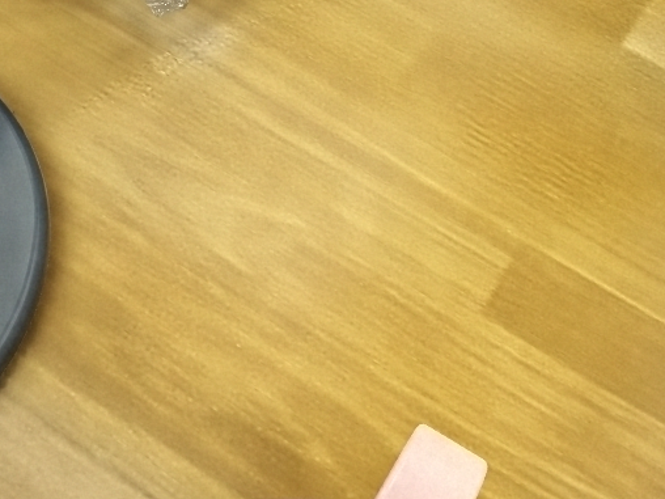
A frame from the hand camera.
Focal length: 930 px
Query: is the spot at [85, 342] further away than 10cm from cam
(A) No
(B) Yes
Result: (B) Yes
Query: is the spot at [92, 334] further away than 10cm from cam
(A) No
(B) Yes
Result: (B) Yes
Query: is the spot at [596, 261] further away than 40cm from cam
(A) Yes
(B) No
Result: (B) No
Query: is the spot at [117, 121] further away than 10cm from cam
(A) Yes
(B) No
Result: (A) Yes
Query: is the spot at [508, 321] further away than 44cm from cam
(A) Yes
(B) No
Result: (B) No
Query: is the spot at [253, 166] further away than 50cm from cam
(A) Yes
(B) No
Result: (B) No
